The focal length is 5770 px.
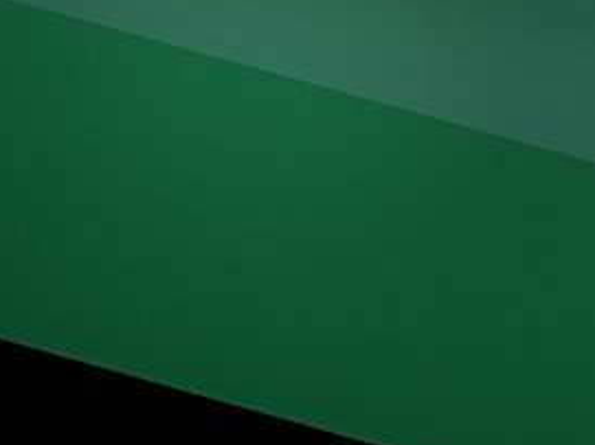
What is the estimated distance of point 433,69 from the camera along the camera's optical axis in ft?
14.146

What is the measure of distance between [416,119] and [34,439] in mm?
848

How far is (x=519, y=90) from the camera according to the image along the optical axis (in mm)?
4307

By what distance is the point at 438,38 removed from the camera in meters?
4.338

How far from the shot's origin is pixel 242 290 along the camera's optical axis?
4.087m

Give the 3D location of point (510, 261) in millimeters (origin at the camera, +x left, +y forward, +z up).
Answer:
(-153, 4148, -28)

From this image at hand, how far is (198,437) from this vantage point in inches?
197.66

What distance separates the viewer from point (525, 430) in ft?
13.195

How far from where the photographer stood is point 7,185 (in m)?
4.134

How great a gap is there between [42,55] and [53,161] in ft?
0.376

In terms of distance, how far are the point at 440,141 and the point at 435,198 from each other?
63 mm

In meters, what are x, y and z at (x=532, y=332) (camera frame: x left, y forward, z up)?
(-0.167, 4.097, -0.078)

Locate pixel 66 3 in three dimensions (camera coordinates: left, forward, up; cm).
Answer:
(17.2, 430.9, 16.4)

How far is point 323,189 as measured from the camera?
4.178m

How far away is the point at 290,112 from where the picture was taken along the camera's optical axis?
423.4 centimetres

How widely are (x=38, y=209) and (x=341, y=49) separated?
31.5 cm
